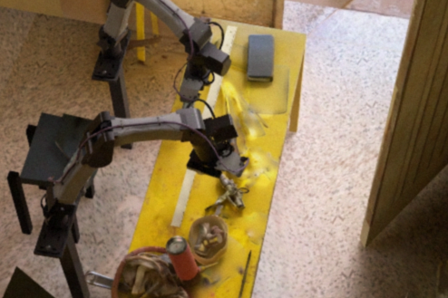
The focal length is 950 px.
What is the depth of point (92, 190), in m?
3.33
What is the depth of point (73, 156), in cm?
297.5
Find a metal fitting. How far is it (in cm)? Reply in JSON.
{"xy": [233, 188], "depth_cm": 275.5}
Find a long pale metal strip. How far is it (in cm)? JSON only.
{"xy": [185, 191], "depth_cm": 277.0}
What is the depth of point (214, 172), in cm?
258.9
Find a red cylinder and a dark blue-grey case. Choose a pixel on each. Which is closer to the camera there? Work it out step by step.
Red cylinder: at (178, 247), depth ~ 247.7 cm
Dark blue-grey case: at (264, 49), depth ~ 304.6 cm
Depths: 247.7 < 304.6
Closer to the camera: red cylinder
